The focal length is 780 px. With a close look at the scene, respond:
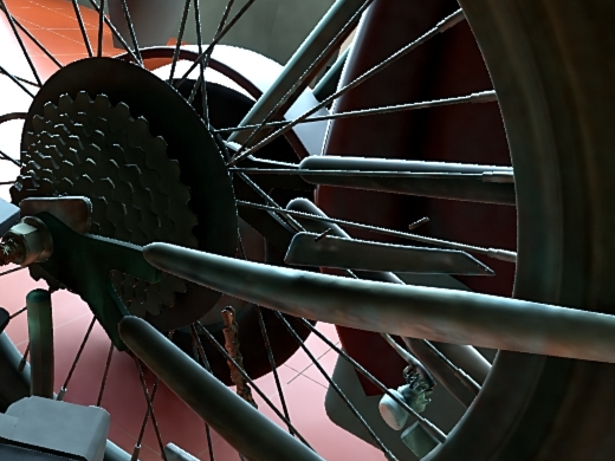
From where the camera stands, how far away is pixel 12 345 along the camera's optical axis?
521 millimetres

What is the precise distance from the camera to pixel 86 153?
0.34m

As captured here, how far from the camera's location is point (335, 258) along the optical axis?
27.8 centimetres

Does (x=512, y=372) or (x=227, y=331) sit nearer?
(x=512, y=372)

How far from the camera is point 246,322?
100.7cm

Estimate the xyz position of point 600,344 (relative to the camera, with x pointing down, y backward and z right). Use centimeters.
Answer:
(3.6, -25.0, 9.3)

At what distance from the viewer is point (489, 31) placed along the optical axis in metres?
0.28

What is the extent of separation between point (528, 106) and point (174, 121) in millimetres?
155

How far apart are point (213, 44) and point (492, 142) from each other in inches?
15.88

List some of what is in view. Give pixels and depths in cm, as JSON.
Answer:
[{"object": "axle nut", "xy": [38, 240], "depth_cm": 32.6}]

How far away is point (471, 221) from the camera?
2.331ft

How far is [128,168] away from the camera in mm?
341

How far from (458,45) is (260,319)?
383mm

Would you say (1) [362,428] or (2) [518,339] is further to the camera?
(1) [362,428]

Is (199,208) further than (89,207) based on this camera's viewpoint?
Yes

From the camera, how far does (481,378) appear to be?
39.7 cm

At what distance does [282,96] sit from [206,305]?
1.693ft

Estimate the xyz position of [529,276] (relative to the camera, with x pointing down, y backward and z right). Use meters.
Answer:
(0.017, -0.303, 0.086)
